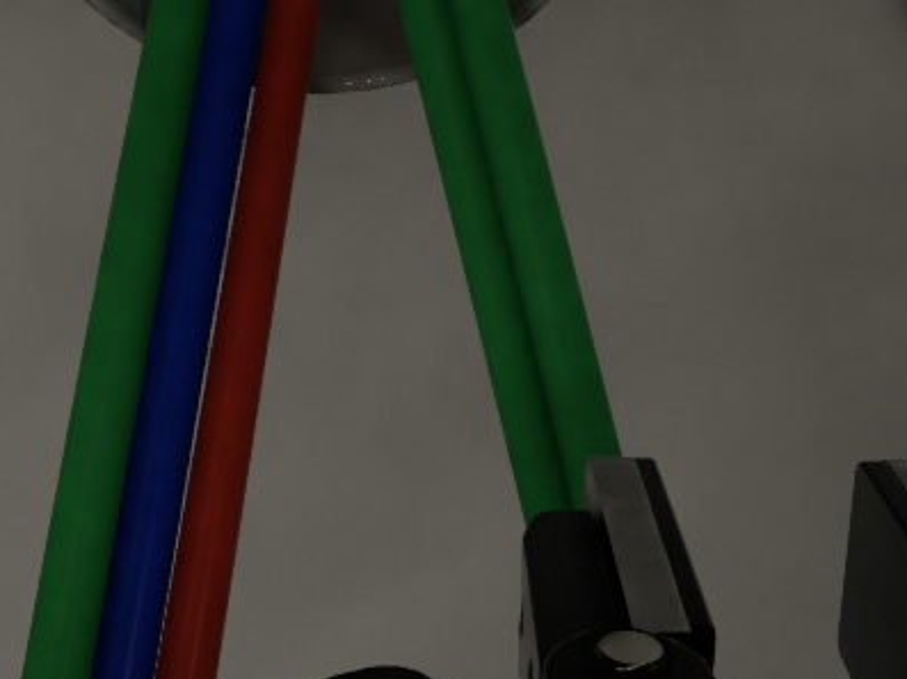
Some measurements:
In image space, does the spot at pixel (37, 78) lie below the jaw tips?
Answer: no
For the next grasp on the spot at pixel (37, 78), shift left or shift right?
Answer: left
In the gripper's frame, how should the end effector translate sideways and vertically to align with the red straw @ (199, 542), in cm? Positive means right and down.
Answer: -6, 2
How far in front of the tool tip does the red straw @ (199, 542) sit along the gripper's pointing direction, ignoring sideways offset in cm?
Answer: 5
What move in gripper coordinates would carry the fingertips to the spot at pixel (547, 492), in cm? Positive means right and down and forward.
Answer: -1, 2, 6
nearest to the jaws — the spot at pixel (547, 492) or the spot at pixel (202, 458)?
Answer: spot at pixel (547, 492)
